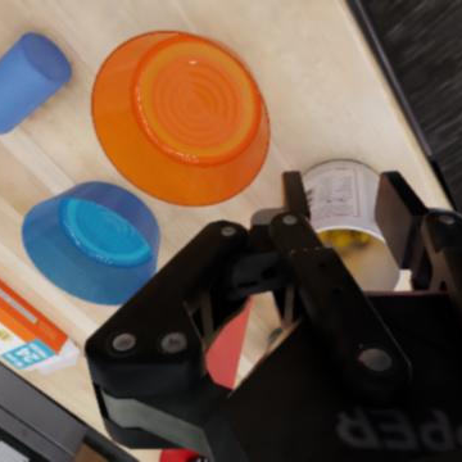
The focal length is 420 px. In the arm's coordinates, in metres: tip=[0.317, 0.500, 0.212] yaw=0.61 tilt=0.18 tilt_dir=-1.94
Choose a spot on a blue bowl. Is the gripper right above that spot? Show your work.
Blue bowl: pixel (114, 254)
Going straight down, the gripper lands at: (333, 79)
Offset right in the picture ~ -0.194 m
Offset up in the picture ~ -0.177 m
Picture right, in the arm's axes = (cos(yaw), sin(yaw)) = (cos(0.61), sin(0.61)) = (0.820, 0.573)
Picture up, in the arm's axes = (-sin(yaw), cos(yaw)) = (-0.573, 0.820)
Move = offset right * picture right + offset up * picture up = -0.194 * (0.820, 0.573) + (-0.177) * (-0.573, 0.820) = (-0.058, -0.256) m
New position = tip + move = (0.317, 0.500) + (-0.058, -0.256) = (0.259, 0.244) m
Length of the move = sqrt((-0.058)**2 + (-0.256)**2) = 0.262 m
Lined up (within 0.02 m)? 0.262 >= 0.02, so no
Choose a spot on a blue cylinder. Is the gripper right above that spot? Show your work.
Blue cylinder: pixel (14, 85)
Going straight down, the gripper lands at: (333, 79)
Offset right in the picture ~ -0.213 m
Offset up in the picture ~ 0.001 m
Picture right, in the arm's axes = (cos(yaw), sin(yaw)) = (cos(0.61), sin(0.61)) = (0.820, 0.573)
Picture up, in the arm's axes = (-sin(yaw), cos(yaw)) = (-0.573, 0.820)
Move = offset right * picture right + offset up * picture up = -0.213 * (0.820, 0.573) + 0.001 * (-0.573, 0.820) = (-0.175, -0.121) m
New position = tip + move = (0.317, 0.500) + (-0.175, -0.121) = (0.142, 0.379) m
Length of the move = sqrt((-0.175)**2 + (-0.121)**2) = 0.213 m
Lined up (within 0.02 m)? 0.213 >= 0.02, so no
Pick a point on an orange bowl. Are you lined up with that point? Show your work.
Orange bowl: pixel (196, 95)
Going straight down, the gripper lands at: (333, 79)
Offset right in the picture ~ -0.095 m
Offset up in the picture ~ -0.013 m
Picture right, in the arm's axes = (cos(yaw), sin(yaw)) = (cos(0.61), sin(0.61)) = (0.820, 0.573)
Picture up, in the arm's axes = (-sin(yaw), cos(yaw)) = (-0.573, 0.820)
Move = offset right * picture right + offset up * picture up = -0.095 * (0.820, 0.573) + (-0.013) * (-0.573, 0.820) = (-0.070, -0.065) m
New position = tip + move = (0.317, 0.500) + (-0.070, -0.065) = (0.247, 0.435) m
Length of the move = sqrt((-0.070)**2 + (-0.065)**2) = 0.096 m
Lined up (within 0.02 m)? 0.096 >= 0.02, so no
